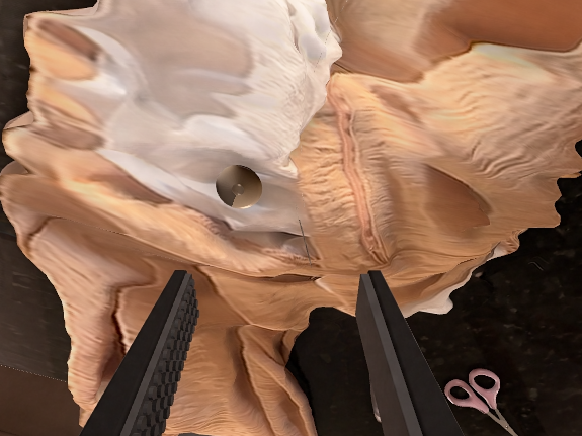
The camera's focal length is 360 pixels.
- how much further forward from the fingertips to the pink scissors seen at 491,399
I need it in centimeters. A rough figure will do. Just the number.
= 7
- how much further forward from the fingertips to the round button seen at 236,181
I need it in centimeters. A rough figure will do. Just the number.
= 5
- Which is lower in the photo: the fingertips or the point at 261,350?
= the point at 261,350
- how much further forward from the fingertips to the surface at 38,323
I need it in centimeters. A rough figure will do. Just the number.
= 13
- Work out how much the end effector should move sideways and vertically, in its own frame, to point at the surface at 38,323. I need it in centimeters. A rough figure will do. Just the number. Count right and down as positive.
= -23, 15
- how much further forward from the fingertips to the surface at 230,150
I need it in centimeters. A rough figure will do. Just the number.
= 5
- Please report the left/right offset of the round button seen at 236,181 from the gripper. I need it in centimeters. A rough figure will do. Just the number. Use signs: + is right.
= -2
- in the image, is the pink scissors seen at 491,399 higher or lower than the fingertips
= lower
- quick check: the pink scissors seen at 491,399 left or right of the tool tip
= right
